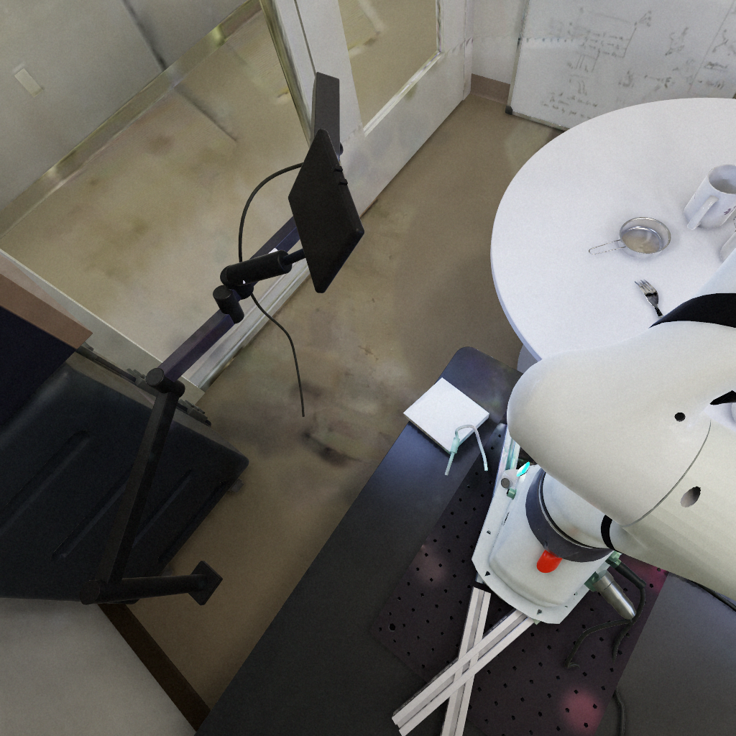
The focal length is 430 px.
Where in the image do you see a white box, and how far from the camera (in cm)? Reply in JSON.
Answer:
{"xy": [434, 413], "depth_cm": 74.3}

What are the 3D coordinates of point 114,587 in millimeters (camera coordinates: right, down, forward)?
(-305, 264, 519)

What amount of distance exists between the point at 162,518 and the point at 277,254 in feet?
3.666

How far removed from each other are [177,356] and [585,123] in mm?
1147

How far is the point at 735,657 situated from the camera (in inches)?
22.74

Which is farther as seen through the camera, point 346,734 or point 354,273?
point 354,273

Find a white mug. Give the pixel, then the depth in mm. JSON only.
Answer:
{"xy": [708, 213], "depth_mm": 897}

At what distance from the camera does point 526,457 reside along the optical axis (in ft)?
2.334

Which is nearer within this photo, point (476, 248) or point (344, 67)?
point (344, 67)

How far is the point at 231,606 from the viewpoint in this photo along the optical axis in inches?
58.03

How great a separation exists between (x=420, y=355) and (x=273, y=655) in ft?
4.031

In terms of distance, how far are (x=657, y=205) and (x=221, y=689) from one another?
1837mm

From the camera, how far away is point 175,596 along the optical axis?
1520 mm

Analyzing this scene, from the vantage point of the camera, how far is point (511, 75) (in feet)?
6.904

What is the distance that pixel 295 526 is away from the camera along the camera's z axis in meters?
1.546

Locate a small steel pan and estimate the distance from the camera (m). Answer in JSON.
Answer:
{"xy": [637, 237], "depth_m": 0.949}

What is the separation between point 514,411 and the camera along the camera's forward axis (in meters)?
0.365

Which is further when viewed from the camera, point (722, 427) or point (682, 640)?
point (682, 640)

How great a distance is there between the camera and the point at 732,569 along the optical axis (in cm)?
28.8

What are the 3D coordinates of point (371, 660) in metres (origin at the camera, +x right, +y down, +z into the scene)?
(0.005, 0.438, 0.645)
